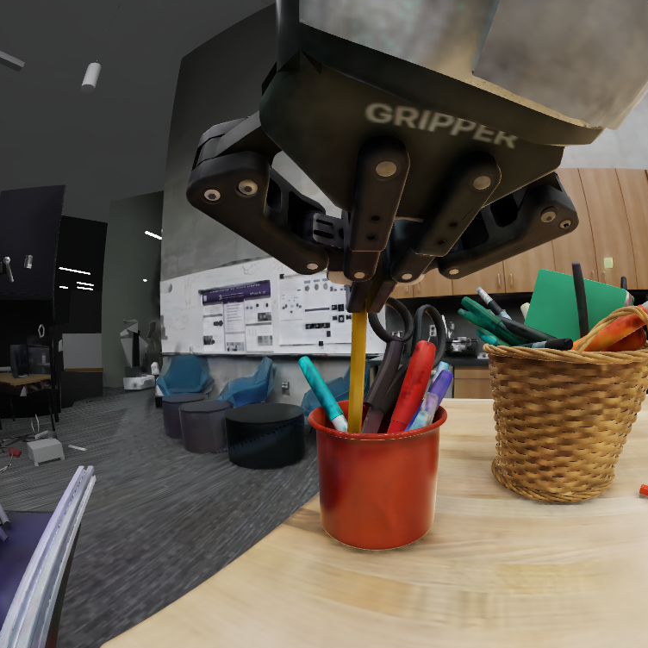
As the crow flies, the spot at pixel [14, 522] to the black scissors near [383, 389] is 44.9 centimetres.
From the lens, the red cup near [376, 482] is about 16.7 centimetres away.
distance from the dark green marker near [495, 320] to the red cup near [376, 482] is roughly 18.4 centimetres
